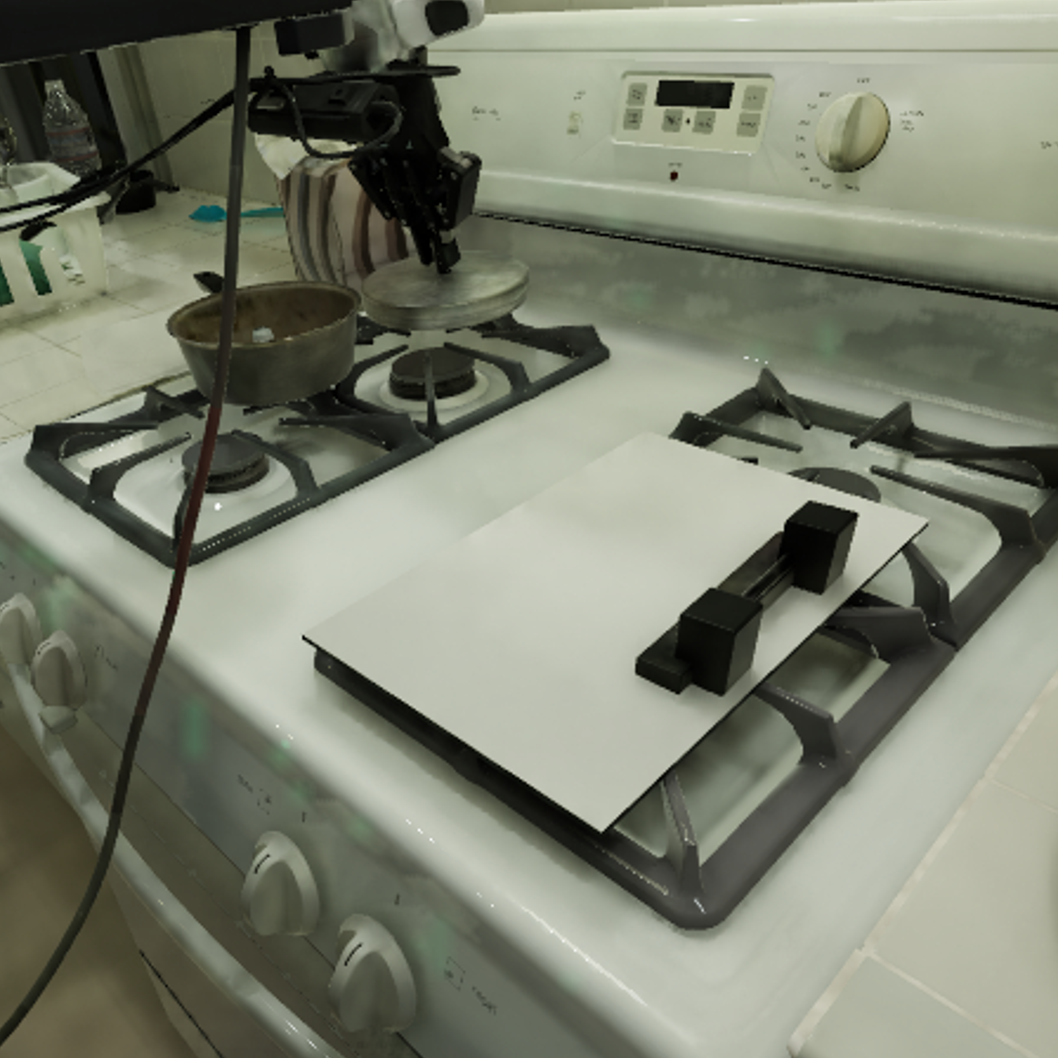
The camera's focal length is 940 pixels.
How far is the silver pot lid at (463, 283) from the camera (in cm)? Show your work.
True span ~ 15.2 cm
Edge pixels: (364, 283), (530, 283)
Apparent span = 530 - 364 = 166 px
Distance = focal length * true span / apparent span = 940 * 15.2 / 166 = 86.1 cm
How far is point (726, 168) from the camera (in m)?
0.729
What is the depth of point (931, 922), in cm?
35.4
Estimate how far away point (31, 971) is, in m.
1.419
